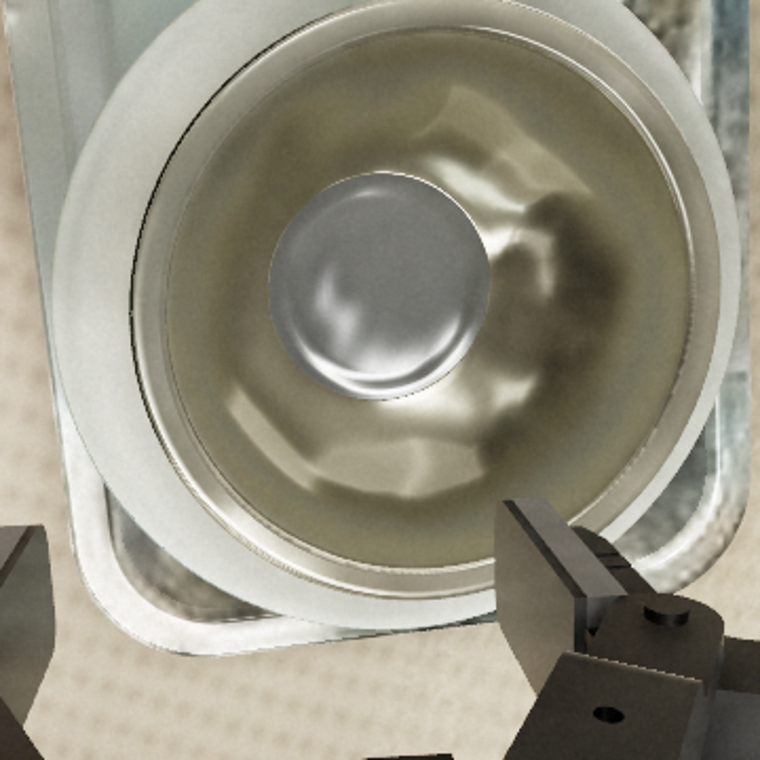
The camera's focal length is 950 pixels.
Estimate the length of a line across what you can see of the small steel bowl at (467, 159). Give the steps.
Physical size ≈ 13.5 cm
Edges: (154, 433), (692, 153)
Size in pixels = sqrt((692 - 154)^2 + (433 - 153)^2) = 607 px
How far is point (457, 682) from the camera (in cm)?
29.5
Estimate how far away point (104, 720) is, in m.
0.280
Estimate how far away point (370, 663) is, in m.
0.289
